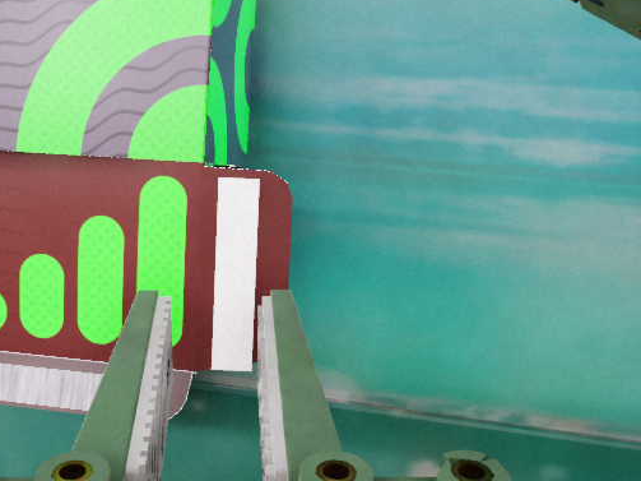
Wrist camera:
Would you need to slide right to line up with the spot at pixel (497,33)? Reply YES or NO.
YES
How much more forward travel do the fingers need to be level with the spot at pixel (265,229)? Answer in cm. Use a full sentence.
Along the gripper's pointing direction, the spot at pixel (265,229) lies ahead of the fingertips by 2.6 centimeters.
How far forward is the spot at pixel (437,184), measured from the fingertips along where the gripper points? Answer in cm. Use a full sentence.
Along the gripper's pointing direction, the spot at pixel (437,184) lies ahead of the fingertips by 6.8 centimeters.
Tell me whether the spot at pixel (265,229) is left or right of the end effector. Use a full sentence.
Horizontally, the spot at pixel (265,229) is offset from the gripper to the right.
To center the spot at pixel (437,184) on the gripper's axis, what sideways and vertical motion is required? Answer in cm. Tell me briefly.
You'd move 6.4 centimeters right and 1.7 centimeters up.
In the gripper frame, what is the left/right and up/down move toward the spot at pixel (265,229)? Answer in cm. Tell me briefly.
Shift 1.2 centimeters right and 1.8 centimeters up.
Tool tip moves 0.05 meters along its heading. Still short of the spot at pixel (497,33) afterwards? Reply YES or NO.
YES
